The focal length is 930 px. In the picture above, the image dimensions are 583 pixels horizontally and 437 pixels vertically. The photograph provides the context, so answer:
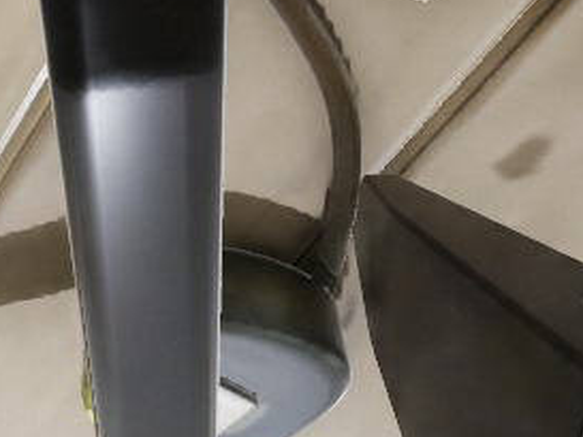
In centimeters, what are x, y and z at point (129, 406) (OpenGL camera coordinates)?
(-2.7, -3.1, -15.5)

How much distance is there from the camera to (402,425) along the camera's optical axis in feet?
0.32

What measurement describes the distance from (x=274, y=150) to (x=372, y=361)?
0.10 metres

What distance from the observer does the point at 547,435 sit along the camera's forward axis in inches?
2.59

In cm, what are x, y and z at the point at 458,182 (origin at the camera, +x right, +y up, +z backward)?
(4.7, 1.1, -27.3)

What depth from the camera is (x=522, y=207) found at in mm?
282

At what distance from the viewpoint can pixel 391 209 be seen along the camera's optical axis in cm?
9.4

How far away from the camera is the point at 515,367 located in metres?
0.07

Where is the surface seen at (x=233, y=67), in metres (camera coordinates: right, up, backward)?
(-0.015, 0.039, -0.237)

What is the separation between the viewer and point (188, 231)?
0.13 metres

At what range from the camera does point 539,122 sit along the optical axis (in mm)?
261

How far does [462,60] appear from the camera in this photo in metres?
0.24

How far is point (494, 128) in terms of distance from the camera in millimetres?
261

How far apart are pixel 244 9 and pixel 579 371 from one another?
0.18m
